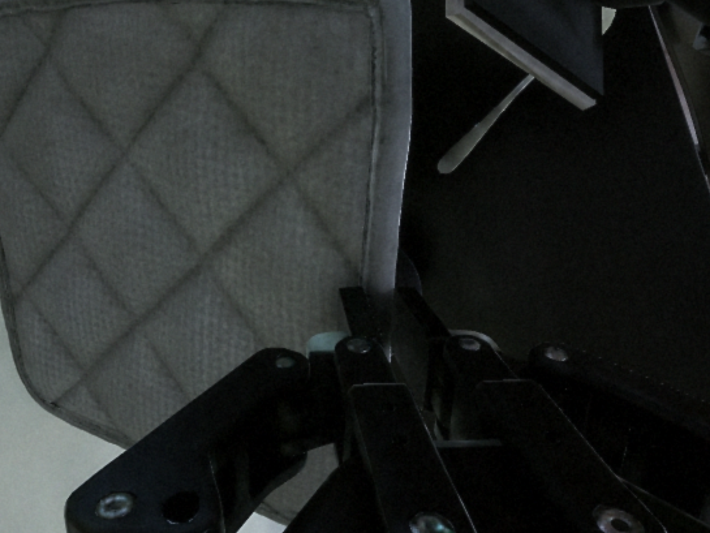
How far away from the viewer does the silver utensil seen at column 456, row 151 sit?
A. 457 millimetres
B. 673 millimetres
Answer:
A
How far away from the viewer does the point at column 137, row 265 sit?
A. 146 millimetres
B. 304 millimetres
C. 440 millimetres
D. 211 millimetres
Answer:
D
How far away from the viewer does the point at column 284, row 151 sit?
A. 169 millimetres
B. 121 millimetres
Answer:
A
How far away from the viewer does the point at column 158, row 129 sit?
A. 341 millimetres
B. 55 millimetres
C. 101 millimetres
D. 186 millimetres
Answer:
D
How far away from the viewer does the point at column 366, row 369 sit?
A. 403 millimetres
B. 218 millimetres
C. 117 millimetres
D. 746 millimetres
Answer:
C
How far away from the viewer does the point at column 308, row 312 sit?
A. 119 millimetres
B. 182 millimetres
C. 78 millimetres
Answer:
B
